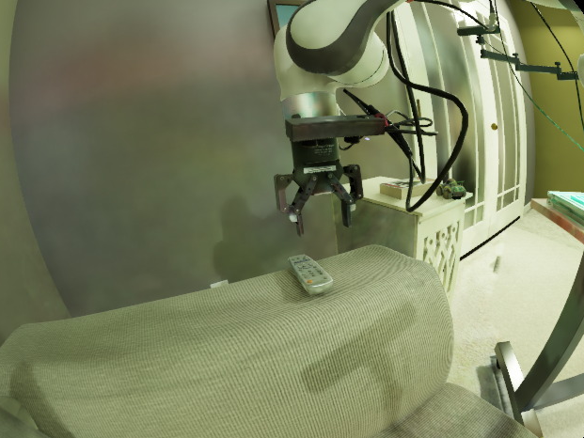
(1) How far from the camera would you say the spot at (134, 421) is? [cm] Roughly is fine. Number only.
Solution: 22
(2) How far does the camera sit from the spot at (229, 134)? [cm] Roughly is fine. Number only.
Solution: 82
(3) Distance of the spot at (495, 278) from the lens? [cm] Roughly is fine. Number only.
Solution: 126
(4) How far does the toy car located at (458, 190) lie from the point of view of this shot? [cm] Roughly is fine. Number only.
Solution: 57
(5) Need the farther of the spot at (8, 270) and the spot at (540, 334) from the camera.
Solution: spot at (540, 334)
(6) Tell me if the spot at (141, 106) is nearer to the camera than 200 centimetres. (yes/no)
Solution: yes
